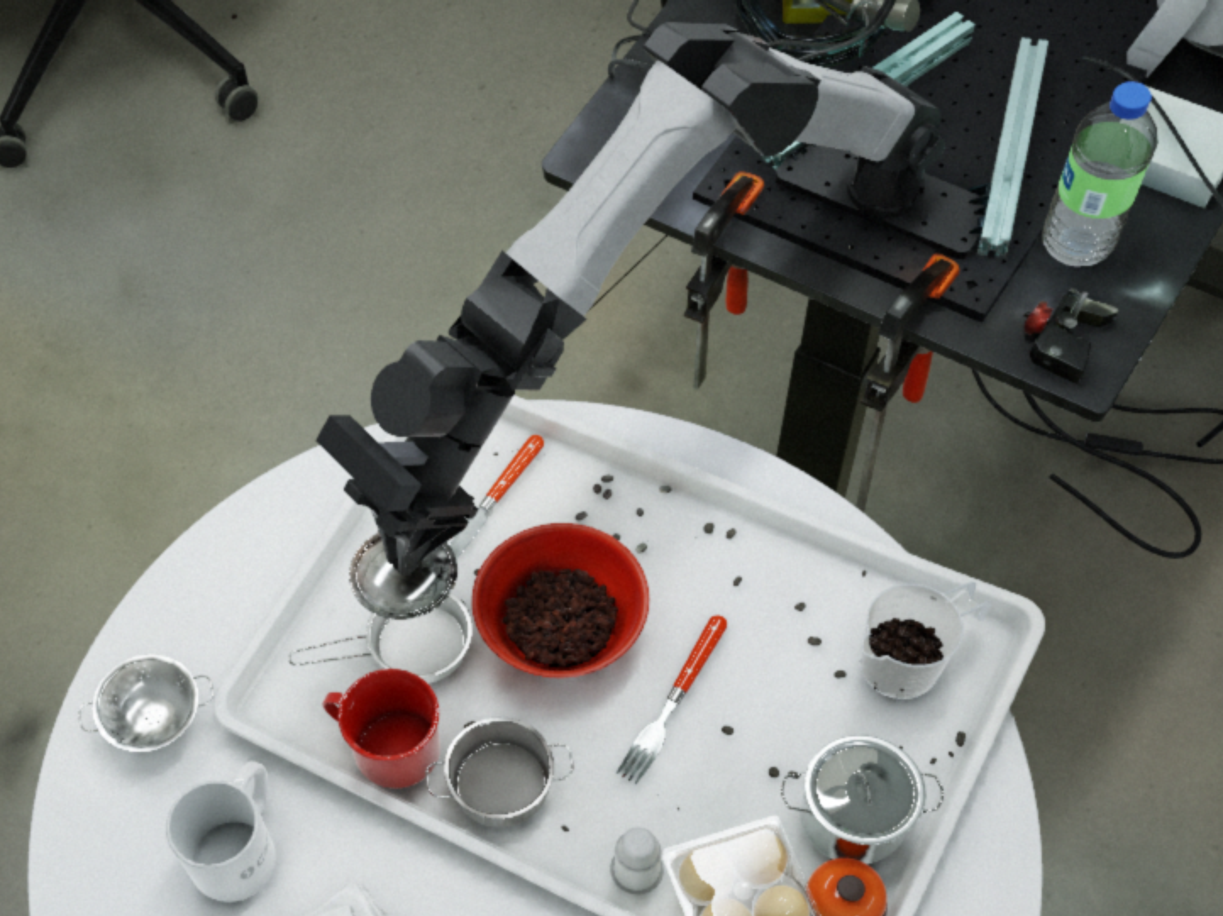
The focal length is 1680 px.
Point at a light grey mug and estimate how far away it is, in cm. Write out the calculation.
Pixel: (212, 833)
Opposite edges: (167, 839), (265, 829)
Size in pixels = √((265 − 167)² + (839 − 829)²) = 99 px
Real size ≈ 8.5 cm
Depth = focal length × real size / size in pixels = 1680 × 8.5 / 99 = 144.2 cm
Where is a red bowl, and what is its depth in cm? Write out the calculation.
Pixel: (551, 542)
Opposite edges: (471, 600), (650, 600)
Size in pixels = 650 − 471 = 179 px
Real size ≈ 16.5 cm
Depth = focal length × real size / size in pixels = 1680 × 16.5 / 179 = 154.9 cm
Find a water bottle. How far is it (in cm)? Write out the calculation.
Pixel: (1112, 171)
Opposite edges: (1067, 159), (1137, 187)
Size in pixels = √((1137 − 1067)² + (187 − 159)²) = 75 px
Real size ≈ 6.4 cm
Depth = focal length × real size / size in pixels = 1680 × 6.4 / 75 = 143.4 cm
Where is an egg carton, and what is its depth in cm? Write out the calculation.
Pixel: (773, 911)
Opposite edges: (684, 913), (802, 874)
Size in pixels = √((802 − 684)² + (913 − 874)²) = 124 px
Real size ≈ 10.6 cm
Depth = focal length × real size / size in pixels = 1680 × 10.6 / 124 = 143.6 cm
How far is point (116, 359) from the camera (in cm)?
273.3
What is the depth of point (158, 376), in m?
2.706
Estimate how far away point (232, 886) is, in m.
1.481
